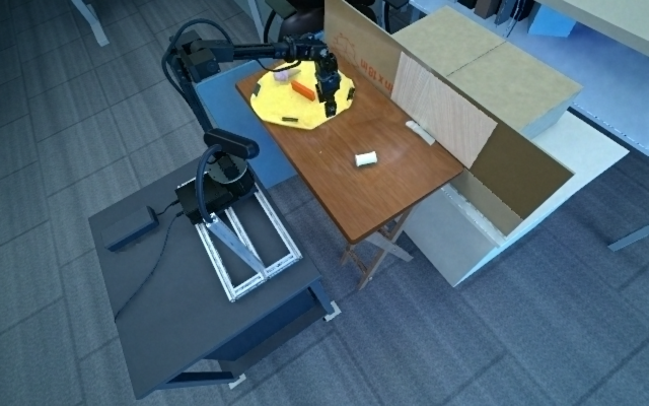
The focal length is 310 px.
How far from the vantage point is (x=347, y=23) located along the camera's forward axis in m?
0.906

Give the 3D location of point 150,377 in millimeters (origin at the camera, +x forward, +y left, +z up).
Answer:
(682, 380, -380)

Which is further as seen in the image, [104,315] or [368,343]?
[104,315]

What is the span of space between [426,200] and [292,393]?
2.888ft

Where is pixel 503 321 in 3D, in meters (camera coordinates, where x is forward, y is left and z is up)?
(1.223, -0.701, -0.463)

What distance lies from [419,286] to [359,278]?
0.253 metres

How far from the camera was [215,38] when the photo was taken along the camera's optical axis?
7.646ft

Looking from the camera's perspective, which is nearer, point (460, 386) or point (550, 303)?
point (460, 386)

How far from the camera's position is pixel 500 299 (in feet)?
4.134

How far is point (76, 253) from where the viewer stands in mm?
1593

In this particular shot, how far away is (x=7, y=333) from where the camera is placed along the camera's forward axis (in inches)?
56.48

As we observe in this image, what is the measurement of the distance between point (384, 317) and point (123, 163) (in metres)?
1.695

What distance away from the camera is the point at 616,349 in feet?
3.730

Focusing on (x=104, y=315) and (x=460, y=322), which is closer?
(x=460, y=322)

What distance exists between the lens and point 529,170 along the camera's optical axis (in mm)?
620

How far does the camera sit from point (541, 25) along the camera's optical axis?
1262mm

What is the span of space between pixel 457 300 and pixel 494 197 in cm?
69.8
